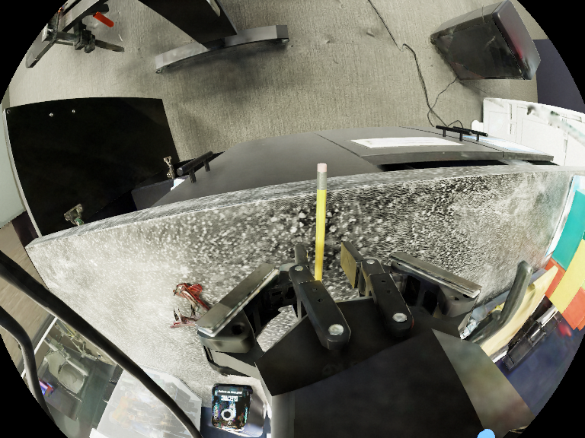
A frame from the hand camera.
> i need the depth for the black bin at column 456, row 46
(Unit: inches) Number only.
22.7
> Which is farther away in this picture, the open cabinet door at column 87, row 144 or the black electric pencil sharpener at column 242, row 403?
open cabinet door
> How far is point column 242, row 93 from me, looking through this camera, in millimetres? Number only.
849
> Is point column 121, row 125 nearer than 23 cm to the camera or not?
No
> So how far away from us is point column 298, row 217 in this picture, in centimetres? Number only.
17.8
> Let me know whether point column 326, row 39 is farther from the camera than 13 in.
Yes
